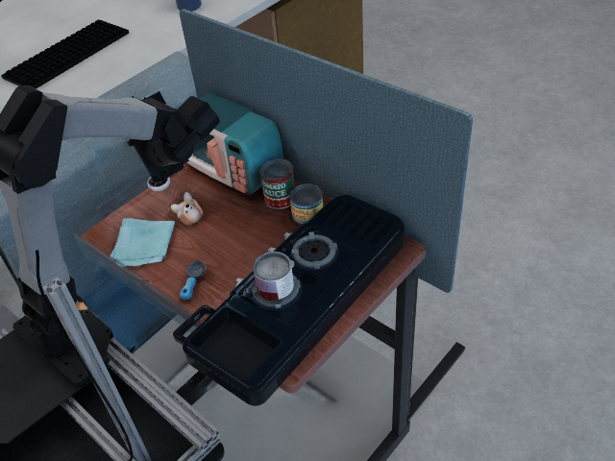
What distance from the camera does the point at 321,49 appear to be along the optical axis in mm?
2497

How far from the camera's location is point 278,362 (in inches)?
42.67

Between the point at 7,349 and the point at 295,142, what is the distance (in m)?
0.668

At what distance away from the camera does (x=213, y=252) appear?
1.328 metres

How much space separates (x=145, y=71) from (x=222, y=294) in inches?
25.58

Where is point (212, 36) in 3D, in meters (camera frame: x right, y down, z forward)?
(-0.190, -0.391, 1.369)

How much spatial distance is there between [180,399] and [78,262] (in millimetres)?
556

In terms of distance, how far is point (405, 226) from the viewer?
4.357 ft

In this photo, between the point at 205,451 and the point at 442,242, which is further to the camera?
the point at 442,242

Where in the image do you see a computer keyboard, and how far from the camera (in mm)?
(88, 42), 1956 mm

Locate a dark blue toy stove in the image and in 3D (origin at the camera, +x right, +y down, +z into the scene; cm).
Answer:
(233, 351), at (-12.5, 20.3, 114.4)

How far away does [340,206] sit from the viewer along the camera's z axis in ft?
4.375

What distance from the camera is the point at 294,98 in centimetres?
131.7

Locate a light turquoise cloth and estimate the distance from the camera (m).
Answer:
(135, 237), 1.358 m

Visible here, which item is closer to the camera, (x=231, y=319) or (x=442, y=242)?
(x=231, y=319)

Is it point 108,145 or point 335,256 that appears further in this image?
point 108,145

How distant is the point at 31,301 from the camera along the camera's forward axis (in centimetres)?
110.4

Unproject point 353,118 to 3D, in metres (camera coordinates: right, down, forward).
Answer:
(0.083, -0.204, 1.242)

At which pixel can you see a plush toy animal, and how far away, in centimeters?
[186, 209], 137.8 centimeters

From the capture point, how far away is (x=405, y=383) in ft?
5.334

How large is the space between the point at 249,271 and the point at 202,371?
0.766ft
